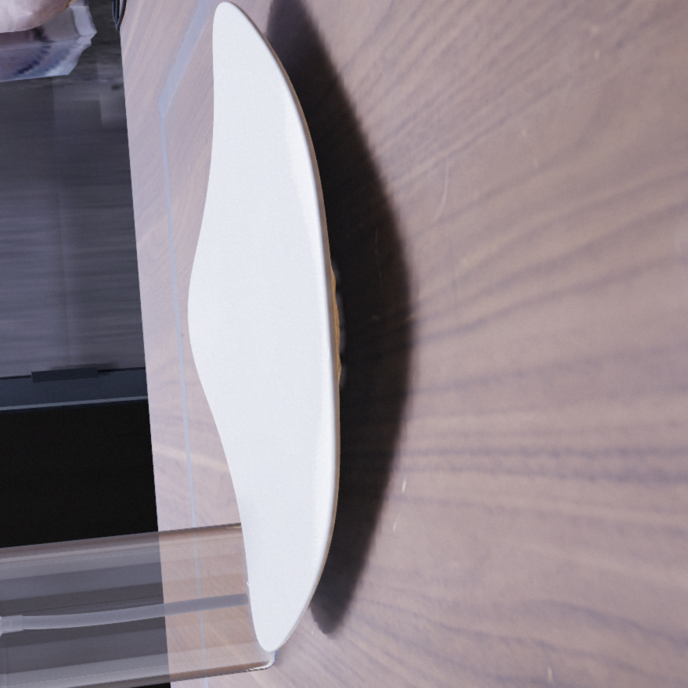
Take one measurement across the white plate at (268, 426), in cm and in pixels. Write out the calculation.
Physical size ≈ 23.5 cm
Edges: (236, 4), (290, 636)
Apparent size = √((290 - 236)² + (636 - 4)²) = 634 px
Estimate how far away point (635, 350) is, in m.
0.21
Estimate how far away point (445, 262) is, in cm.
29.4
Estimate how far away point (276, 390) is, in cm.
47.2
